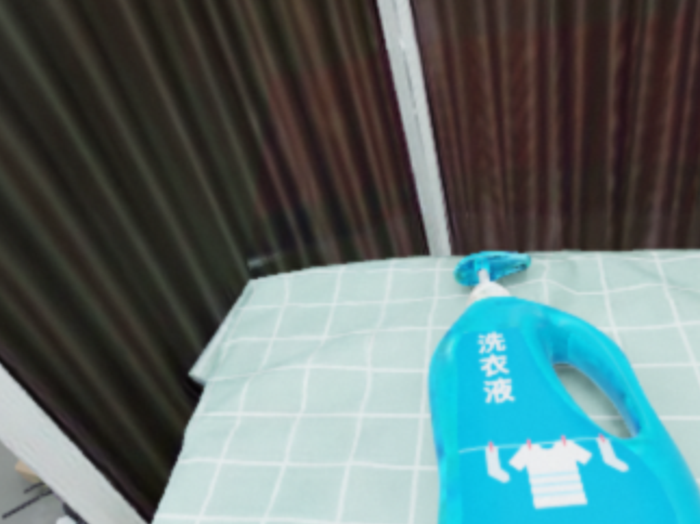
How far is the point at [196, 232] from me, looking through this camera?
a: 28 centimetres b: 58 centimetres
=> b
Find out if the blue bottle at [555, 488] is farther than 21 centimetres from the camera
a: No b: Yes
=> b
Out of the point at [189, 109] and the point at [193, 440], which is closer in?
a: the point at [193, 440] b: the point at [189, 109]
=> a
